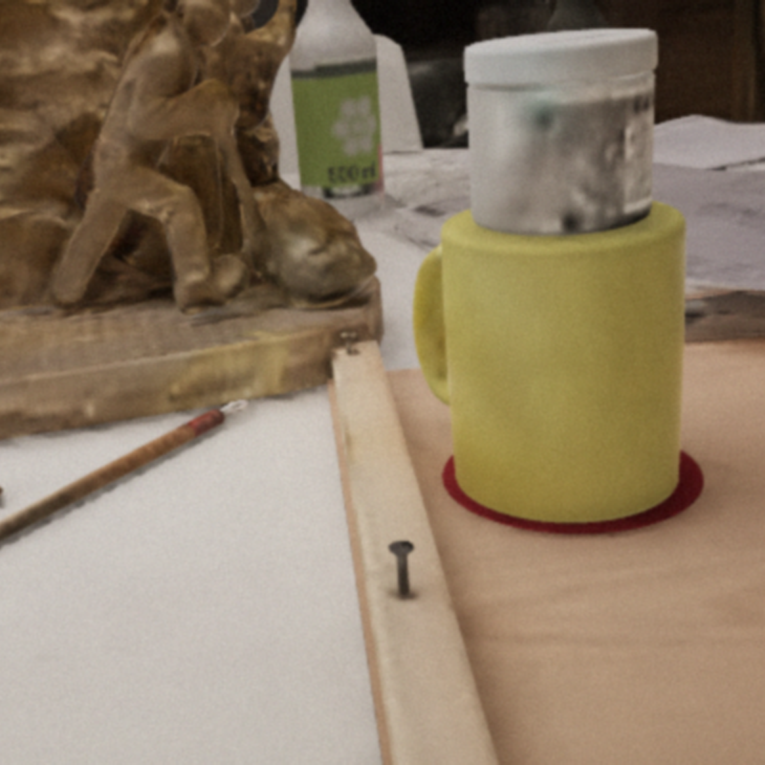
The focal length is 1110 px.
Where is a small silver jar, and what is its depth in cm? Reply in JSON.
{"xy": [553, 136], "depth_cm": 33.4}
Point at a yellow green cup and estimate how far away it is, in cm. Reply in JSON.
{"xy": [544, 354], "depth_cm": 34.9}
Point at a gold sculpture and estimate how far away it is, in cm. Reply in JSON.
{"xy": [10, 312], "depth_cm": 60.0}
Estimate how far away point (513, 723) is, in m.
0.28
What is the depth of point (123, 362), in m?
0.50
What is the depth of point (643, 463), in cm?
36.3
